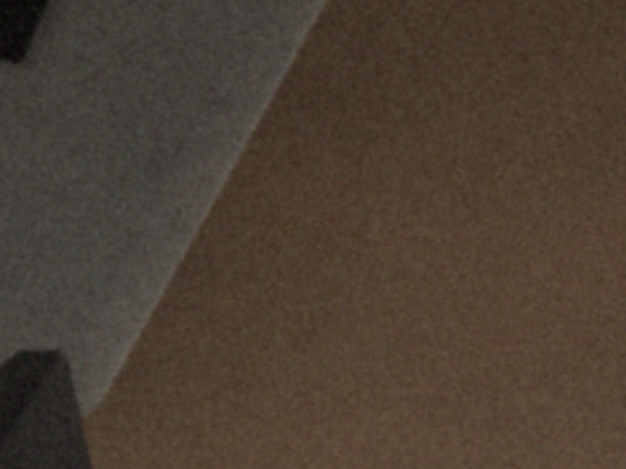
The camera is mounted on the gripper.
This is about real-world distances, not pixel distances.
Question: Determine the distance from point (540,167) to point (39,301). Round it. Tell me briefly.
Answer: The 3D distance between point (540,167) and point (39,301) comes to 0.38 metres.

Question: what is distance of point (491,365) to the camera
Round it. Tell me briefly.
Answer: Point (491,365) lies at roughly 1.22 metres from the camera.

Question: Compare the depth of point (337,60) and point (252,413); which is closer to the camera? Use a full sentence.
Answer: In this photo, of point (337,60) and point (252,413), the one closer to the camera is point (337,60).

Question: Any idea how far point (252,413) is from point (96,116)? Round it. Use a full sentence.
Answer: A straight line from point (252,413) to point (96,116) would be 0.47 metres long.

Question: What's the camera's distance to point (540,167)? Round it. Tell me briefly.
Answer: The distance from the camera to point (540,167) is 1.10 metres.

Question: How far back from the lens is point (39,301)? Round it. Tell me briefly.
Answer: The z-distance from the camera to point (39,301) is 0.95 metres.

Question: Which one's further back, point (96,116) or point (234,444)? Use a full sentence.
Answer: In this photo, of point (96,116) and point (234,444), the more distant one is point (234,444).

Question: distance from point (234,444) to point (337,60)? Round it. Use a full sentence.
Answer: In the real scene, point (234,444) and point (337,60) are separated by 0.40 metres, point to point.

